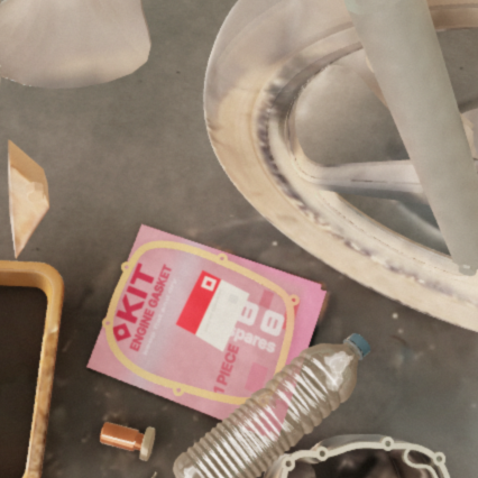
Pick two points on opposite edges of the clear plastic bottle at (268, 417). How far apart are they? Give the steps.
Actual size ~ 7.4 cm
Edges: (250, 396), (293, 445)
Size in pixels = sqrt((293 - 250)**2 + (445 - 396)**2) = 65 px
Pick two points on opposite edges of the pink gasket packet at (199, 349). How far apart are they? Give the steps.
Actual size ~ 21.3 cm
Edges: (181, 403), (232, 254)
Size in pixels = sqrt((232 - 181)**2 + (403 - 254)**2) = 157 px
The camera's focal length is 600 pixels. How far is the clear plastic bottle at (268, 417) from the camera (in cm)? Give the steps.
Distance = focal length * actual size / size in pixels = 600 * 7.4 / 65 = 68.3 cm
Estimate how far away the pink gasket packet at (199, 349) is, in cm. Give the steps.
Distance = focal length * actual size / size in pixels = 600 * 21.3 / 157 = 81.4 cm
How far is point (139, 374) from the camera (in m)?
0.774
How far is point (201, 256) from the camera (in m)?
0.826
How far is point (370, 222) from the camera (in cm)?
73.7
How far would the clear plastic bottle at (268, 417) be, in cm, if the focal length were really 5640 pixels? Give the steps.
Distance = focal length * actual size / size in pixels = 5640 * 7.4 / 65 = 642.1 cm
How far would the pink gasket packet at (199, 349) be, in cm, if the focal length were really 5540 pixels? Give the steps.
Distance = focal length * actual size / size in pixels = 5540 * 21.3 / 157 = 751.6 cm
